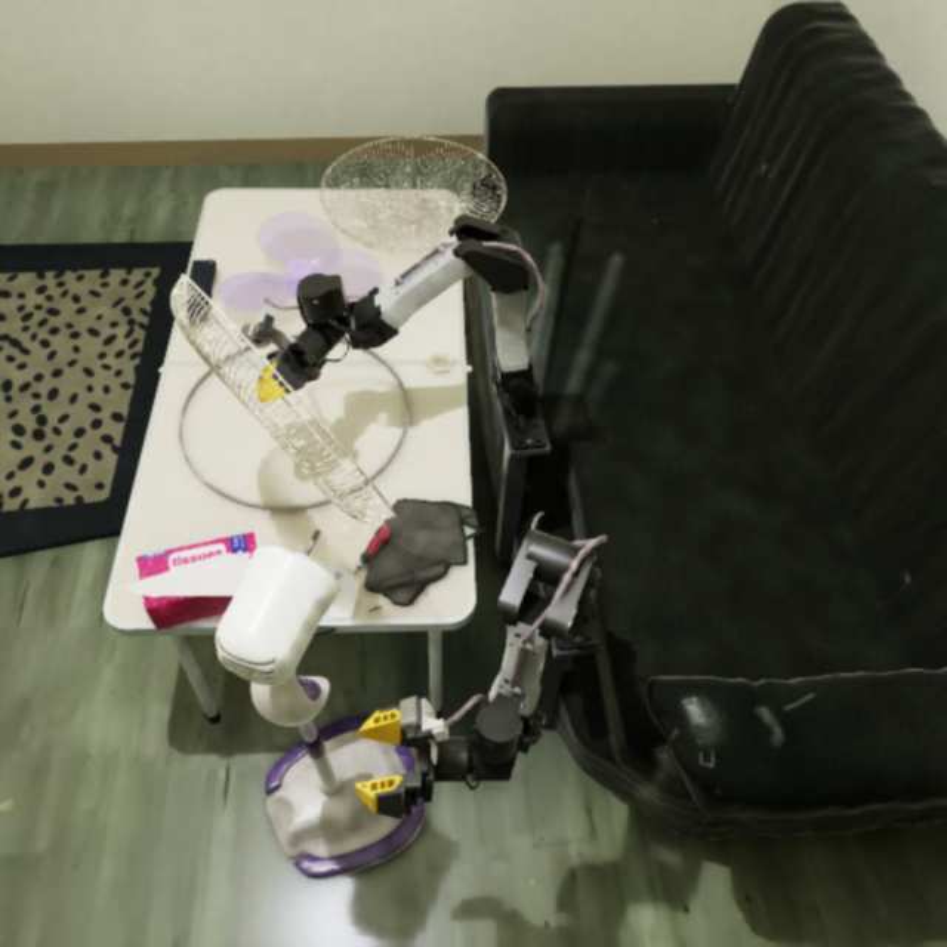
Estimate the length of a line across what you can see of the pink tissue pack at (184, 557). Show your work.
Real size ≈ 19.6 cm
Endpoints: (137, 568), (260, 542)
Apparent size = √((260 − 137)² + (568 − 542)²) = 126 px
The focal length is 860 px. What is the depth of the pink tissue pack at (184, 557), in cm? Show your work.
Distance = focal length × real size / apparent size = 860 × 19.6 / 126 = 133.8 cm
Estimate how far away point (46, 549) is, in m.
2.128
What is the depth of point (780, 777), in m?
1.257
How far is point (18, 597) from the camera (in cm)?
204.8
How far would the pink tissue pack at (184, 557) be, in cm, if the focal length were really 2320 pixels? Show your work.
Distance = focal length × real size / apparent size = 2320 × 19.6 / 126 = 360.9 cm
